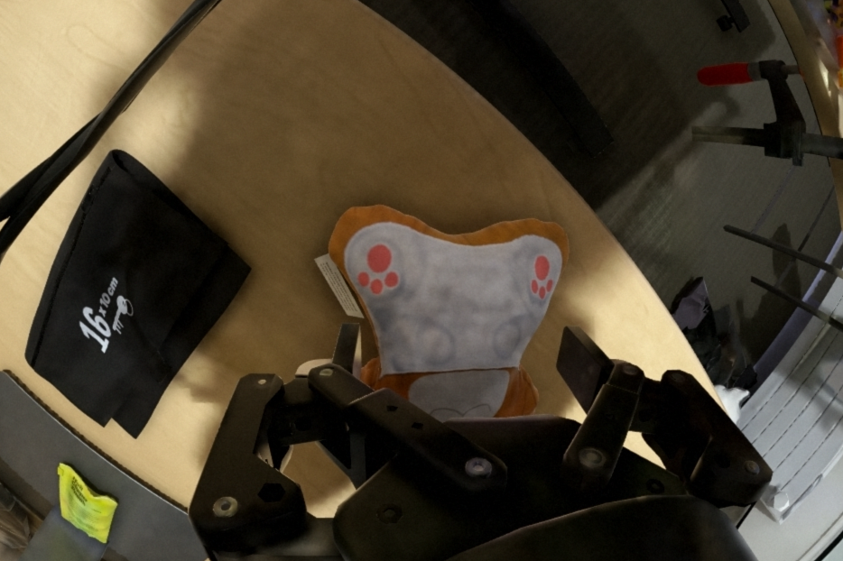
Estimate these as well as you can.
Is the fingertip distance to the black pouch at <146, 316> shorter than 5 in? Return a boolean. false
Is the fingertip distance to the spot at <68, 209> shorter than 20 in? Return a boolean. true
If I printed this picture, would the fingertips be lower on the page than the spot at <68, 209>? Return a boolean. true
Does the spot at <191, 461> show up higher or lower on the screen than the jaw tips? lower
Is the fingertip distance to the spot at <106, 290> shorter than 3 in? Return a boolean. false
